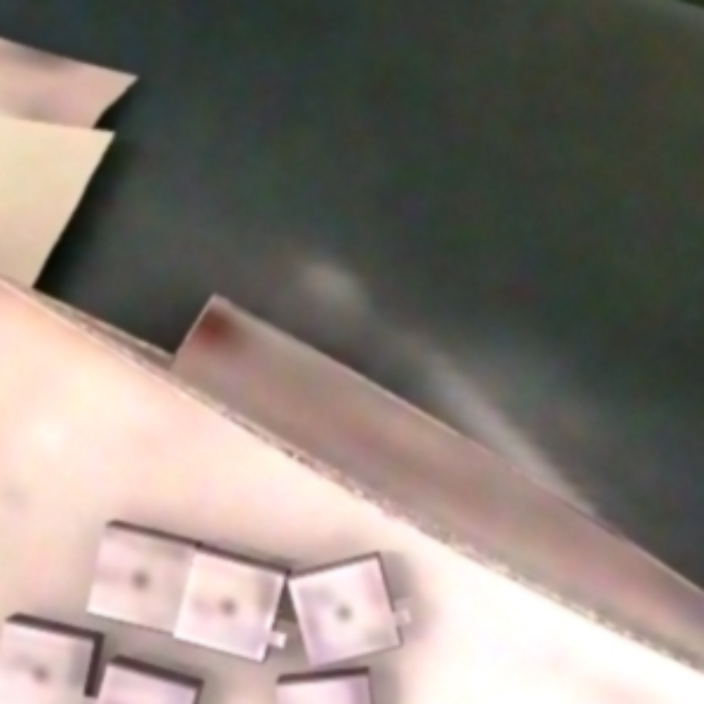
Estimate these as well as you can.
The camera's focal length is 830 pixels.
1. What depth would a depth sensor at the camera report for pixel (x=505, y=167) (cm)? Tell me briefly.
It's 20.6 cm away.
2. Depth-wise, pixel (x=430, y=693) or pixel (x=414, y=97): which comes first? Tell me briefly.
Pixel (x=430, y=693), it seems.
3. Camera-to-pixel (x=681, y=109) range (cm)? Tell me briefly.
It's about 20.0 cm away.
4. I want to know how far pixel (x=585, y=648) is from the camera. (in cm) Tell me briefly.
14.2 cm, roughly.
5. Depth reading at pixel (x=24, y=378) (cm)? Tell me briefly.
Approximately 15.9 cm.
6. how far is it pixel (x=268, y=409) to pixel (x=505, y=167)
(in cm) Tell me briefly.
It comes to 8.6 cm.
